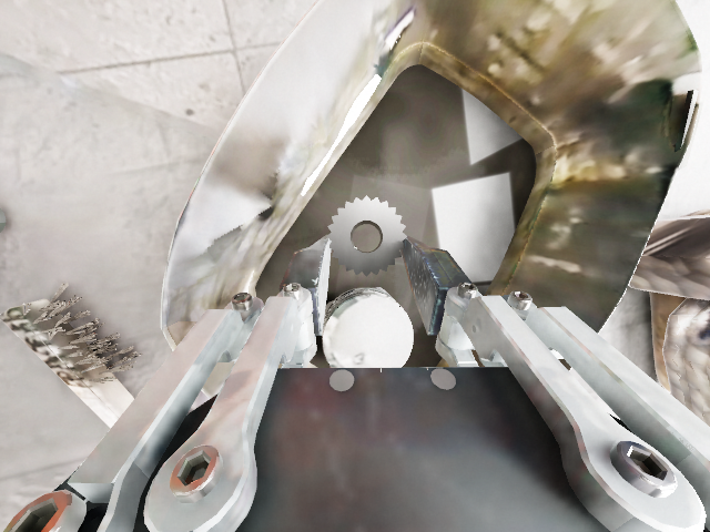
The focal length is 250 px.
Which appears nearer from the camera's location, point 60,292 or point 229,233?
point 229,233

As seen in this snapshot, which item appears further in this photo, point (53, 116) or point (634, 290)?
point (634, 290)

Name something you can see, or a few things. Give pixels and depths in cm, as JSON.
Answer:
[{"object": "brush", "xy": [62, 350], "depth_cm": 18.6}, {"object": "steel sprocket", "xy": [352, 222], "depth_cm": 12.3}]

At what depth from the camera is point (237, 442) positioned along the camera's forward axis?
0.108 feet

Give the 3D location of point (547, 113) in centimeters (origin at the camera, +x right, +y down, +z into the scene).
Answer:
(13.6, -10.8, 17.9)

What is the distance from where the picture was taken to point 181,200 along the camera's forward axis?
20.0 centimetres

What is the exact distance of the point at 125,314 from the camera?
0.206 meters

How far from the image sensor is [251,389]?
0.039 m

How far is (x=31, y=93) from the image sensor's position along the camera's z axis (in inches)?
7.17

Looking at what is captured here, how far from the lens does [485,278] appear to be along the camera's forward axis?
215mm

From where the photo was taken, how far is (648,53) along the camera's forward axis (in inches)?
5.04

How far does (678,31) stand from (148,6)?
31.6 cm

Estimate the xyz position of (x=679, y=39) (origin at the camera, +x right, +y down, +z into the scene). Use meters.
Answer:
(0.151, -0.106, 0.118)

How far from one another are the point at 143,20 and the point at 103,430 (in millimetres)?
325

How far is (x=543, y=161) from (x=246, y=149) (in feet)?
0.722

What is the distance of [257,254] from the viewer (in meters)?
0.175

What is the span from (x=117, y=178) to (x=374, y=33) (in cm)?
20.9

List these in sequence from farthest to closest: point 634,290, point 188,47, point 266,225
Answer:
point 634,290, point 188,47, point 266,225
